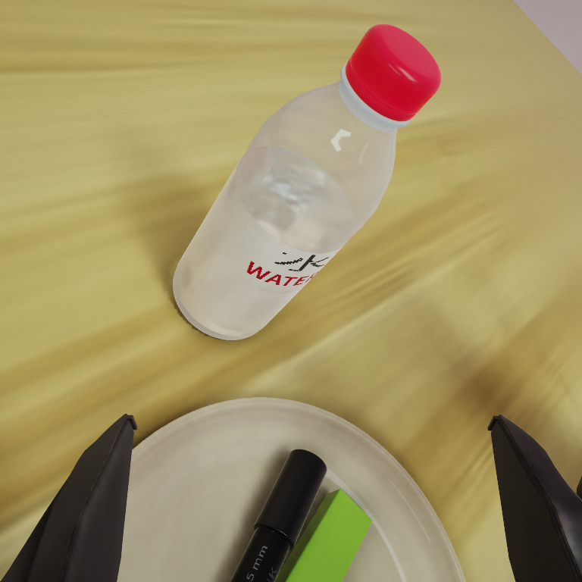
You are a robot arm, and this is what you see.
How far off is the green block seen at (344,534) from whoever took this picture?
~240 millimeters
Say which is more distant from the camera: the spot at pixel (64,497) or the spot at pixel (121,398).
the spot at pixel (121,398)
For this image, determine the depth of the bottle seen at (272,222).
~206 millimeters
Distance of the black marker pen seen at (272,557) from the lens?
~212 millimeters
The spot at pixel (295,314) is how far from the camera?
~316 millimeters
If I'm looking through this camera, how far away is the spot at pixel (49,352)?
~233 millimeters
